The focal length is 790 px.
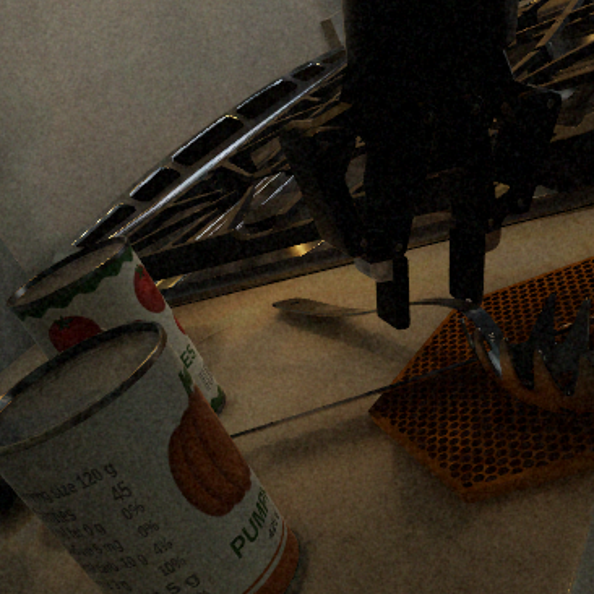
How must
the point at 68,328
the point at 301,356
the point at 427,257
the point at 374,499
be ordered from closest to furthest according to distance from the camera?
the point at 374,499
the point at 68,328
the point at 301,356
the point at 427,257

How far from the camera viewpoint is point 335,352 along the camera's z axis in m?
0.483

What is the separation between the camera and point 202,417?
28.9cm

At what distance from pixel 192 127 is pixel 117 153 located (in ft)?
0.463

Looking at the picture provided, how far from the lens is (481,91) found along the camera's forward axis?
358 millimetres

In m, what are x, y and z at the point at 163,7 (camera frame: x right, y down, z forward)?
(-0.165, -0.364, 1.103)

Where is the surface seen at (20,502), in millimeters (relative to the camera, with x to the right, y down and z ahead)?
(-173, 131, 506)

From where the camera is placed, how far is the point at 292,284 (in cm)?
62.9

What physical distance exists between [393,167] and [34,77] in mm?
676

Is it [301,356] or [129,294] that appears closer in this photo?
[129,294]

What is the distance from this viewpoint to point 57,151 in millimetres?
931

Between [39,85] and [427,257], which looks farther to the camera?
[39,85]

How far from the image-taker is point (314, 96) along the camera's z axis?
115.0cm

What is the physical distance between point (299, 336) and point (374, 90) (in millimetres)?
227

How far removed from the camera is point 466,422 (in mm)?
340

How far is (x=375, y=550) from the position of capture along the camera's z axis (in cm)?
30.2

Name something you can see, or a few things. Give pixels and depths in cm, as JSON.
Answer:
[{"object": "large white can", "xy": [182, 513], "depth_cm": 27.5}]

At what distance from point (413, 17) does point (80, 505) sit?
217 mm
